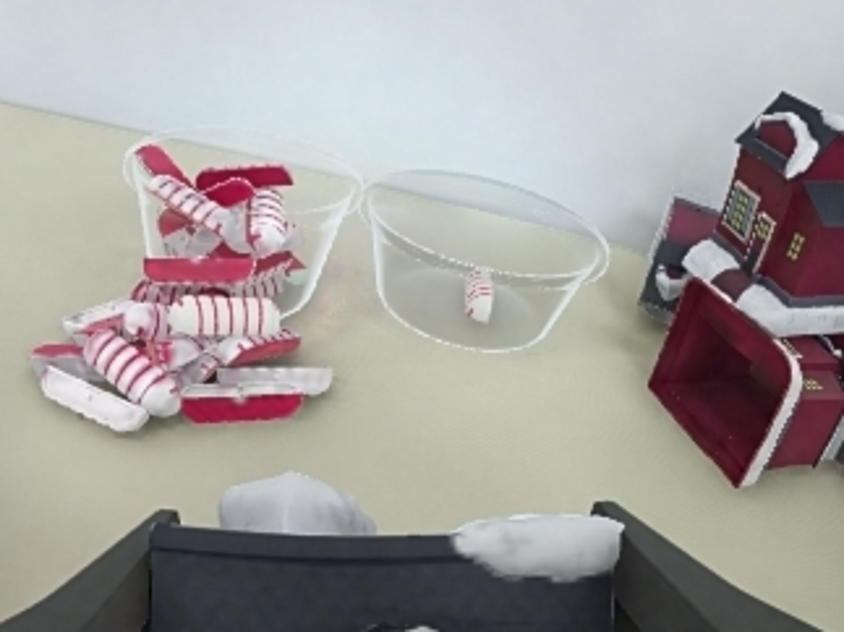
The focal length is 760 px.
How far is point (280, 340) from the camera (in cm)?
34.9
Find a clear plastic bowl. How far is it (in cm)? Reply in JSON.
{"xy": [508, 285], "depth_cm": 35.9}
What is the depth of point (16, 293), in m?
0.376
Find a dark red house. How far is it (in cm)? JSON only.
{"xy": [717, 400], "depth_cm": 37.9}
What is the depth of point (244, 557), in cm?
8.9
